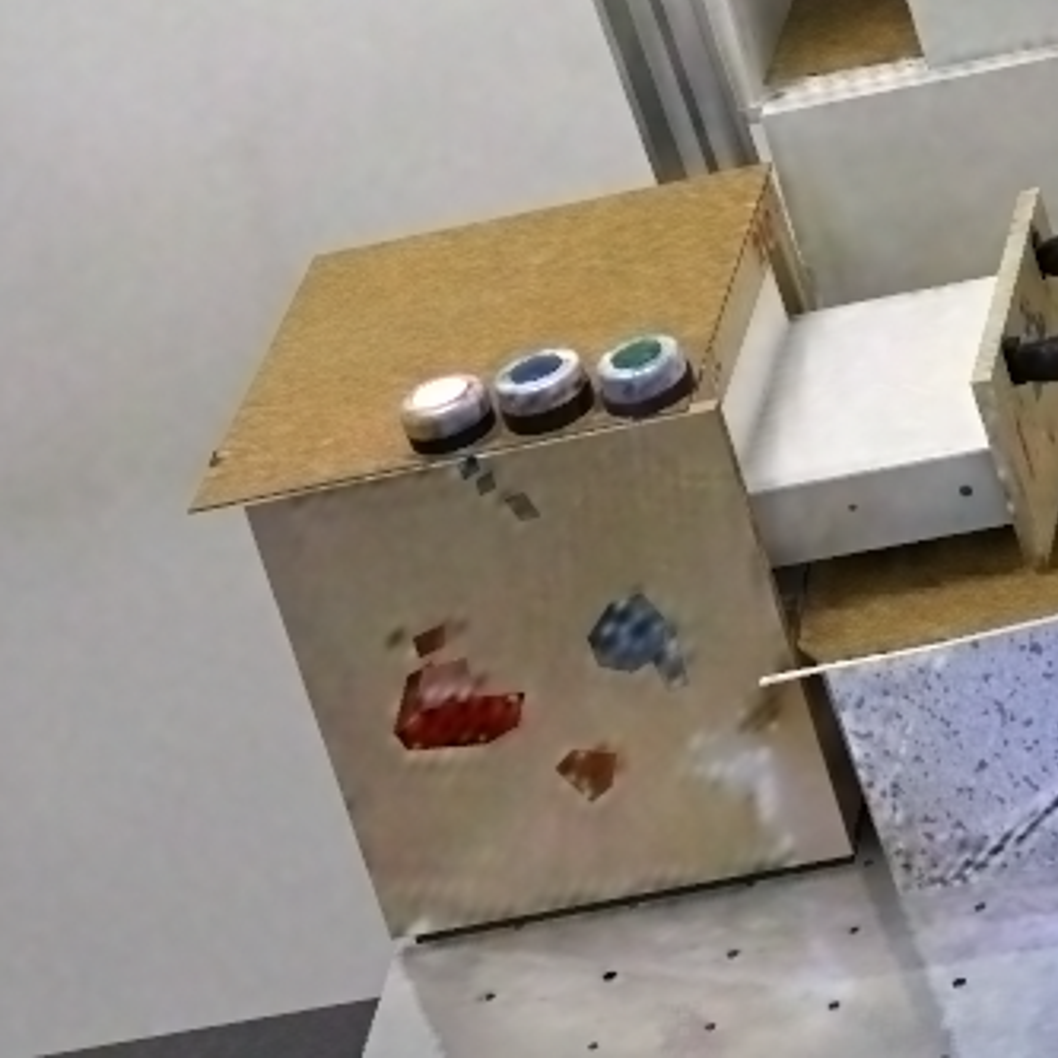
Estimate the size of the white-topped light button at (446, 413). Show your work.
True span ≈ 7.1 cm
Edges: (403, 428), (492, 399)
Span in the image = √((492 − 403)² + (428 − 399)²) = 94 px
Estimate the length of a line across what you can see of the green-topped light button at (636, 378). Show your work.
True span ≈ 7.0 cm
Edges: (600, 390), (689, 361)
Span in the image = √((689 − 600)² + (390 − 361)²) = 94 px
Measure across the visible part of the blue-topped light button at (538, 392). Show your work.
True span ≈ 7.1 cm
Edges: (498, 406), (587, 377)
Span in the image = √((587 − 498)² + (406 − 377)²) = 94 px
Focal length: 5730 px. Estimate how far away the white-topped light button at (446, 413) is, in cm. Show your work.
Depth = focal length × true span / span in the image = 5730 × 7.1 / 94 = 432.8 cm
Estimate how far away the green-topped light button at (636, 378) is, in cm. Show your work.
Depth = focal length × true span / span in the image = 5730 × 7.0 / 94 = 426.7 cm
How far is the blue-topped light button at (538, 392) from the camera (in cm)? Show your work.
Depth = focal length × true span / span in the image = 5730 × 7.1 / 94 = 432.8 cm
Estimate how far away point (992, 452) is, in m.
4.335
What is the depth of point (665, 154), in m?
4.701
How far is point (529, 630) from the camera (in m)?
4.416
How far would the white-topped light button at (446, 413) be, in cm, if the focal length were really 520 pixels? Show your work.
Depth = focal length × true span / span in the image = 520 × 7.1 / 94 = 39.3 cm
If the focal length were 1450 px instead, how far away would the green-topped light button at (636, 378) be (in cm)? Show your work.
Depth = focal length × true span / span in the image = 1450 × 7.0 / 94 = 108.0 cm
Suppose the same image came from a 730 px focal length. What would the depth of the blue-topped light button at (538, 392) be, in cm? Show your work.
Depth = focal length × true span / span in the image = 730 × 7.1 / 94 = 55.1 cm
